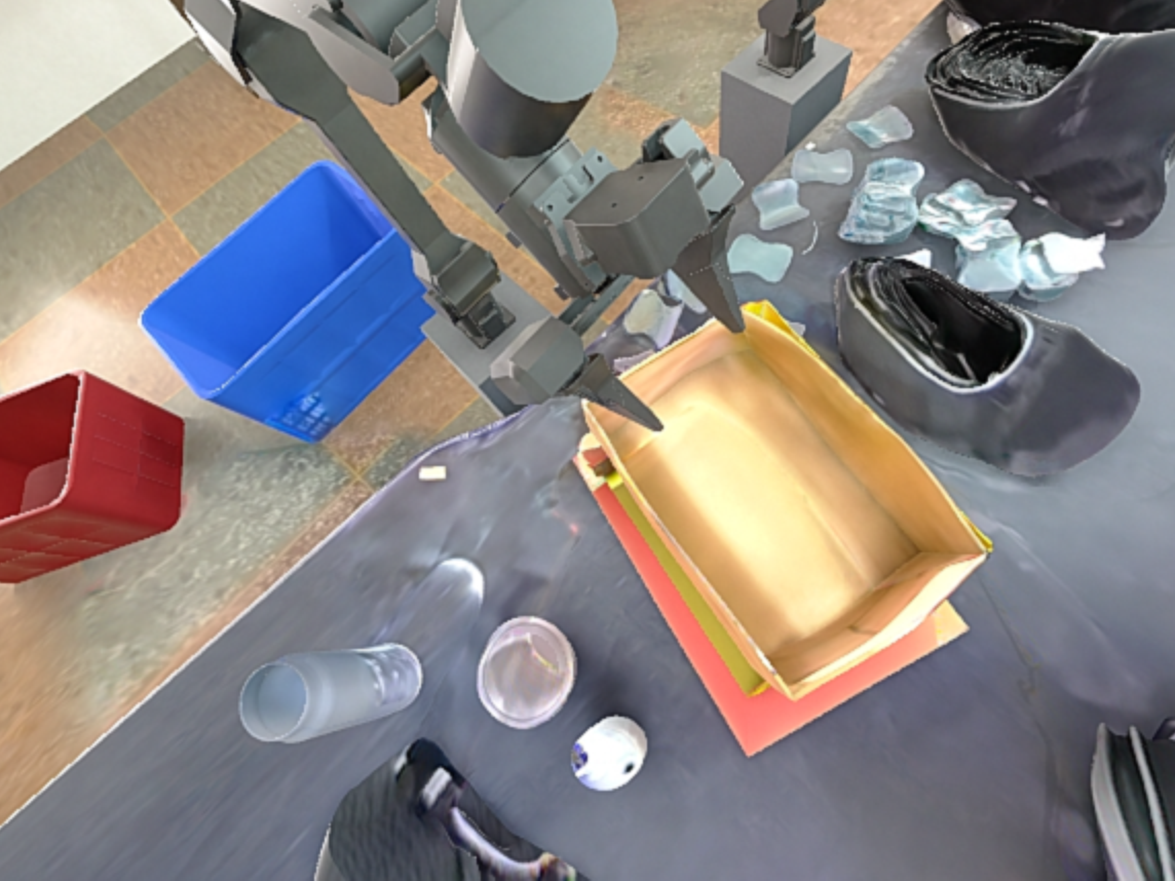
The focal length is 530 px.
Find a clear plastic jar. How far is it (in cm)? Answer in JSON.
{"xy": [278, 691], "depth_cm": 45.2}
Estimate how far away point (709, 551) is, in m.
0.50
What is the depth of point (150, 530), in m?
1.52
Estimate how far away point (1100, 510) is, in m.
0.51
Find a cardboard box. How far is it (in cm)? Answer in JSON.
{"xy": [847, 571], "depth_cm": 47.9}
